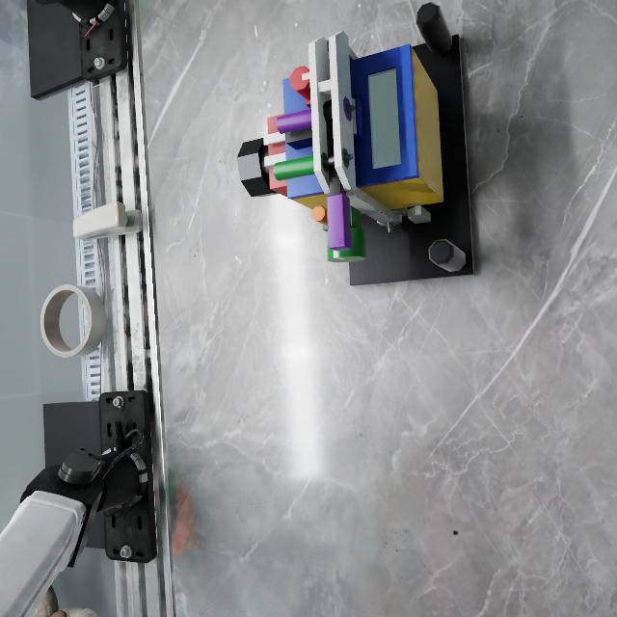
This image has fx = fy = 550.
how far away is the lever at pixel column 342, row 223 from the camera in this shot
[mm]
397 mm

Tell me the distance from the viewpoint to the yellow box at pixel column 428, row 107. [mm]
459 mm

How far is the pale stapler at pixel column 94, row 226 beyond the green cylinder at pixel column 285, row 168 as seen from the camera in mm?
255 mm

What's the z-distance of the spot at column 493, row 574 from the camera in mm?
494 mm

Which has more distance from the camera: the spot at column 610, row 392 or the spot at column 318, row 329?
the spot at column 318, row 329

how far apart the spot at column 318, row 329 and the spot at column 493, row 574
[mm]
281 mm

